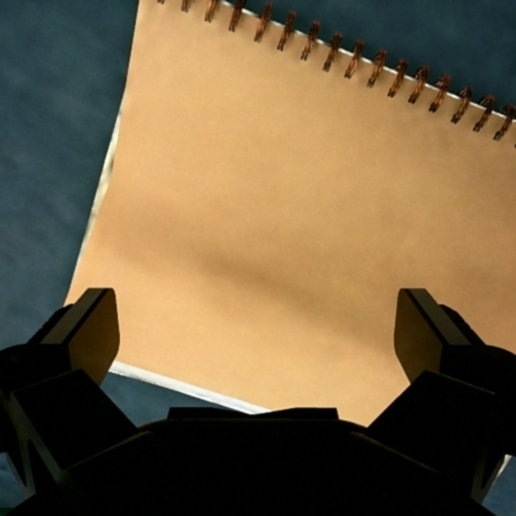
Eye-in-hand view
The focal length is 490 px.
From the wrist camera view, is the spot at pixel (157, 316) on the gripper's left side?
yes
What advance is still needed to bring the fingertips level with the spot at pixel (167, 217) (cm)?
Approximately 4.0cm.
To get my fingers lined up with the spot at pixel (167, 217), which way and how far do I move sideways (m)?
Roughly 0.034m left for the spot at pixel (167, 217).
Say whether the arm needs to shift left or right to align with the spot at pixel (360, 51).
It's right for the spot at pixel (360, 51).
